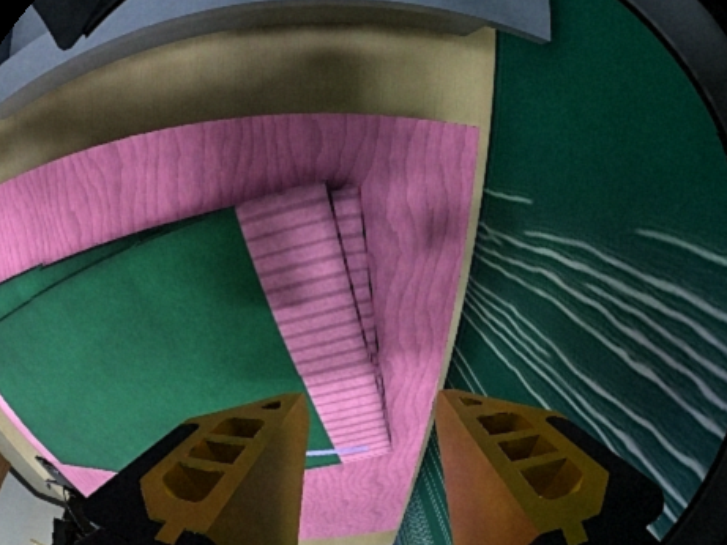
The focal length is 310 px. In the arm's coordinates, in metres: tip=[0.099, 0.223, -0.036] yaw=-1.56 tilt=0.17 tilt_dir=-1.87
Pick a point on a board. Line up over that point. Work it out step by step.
Board: pixel (231, 159)
Where the gripper would land: (354, 335)
Offset right in the picture ≈ -0.039 m
Offset up in the picture ≈ 0.071 m
Picture right, in the arm's axes = (cos(yaw), sin(yaw)) = (cos(-1.56), sin(-1.56)) = (0.011, -1.000)
Picture up, in the arm's axes = (-sin(yaw), cos(yaw)) = (1.000, 0.011)
Move = offset right × picture right + offset up × picture up = -0.039 × (0.011, -1.000) + 0.071 × (1.000, 0.011) = (0.071, 0.040) m
New position = tip + move = (0.099, 0.223) + (0.071, 0.040) = (0.170, 0.263) m
Length of the move = √(0.071² + 0.040²) = 0.081 m
Lined up already (within 0.02 m)? 0.081 ≥ 0.02, so no
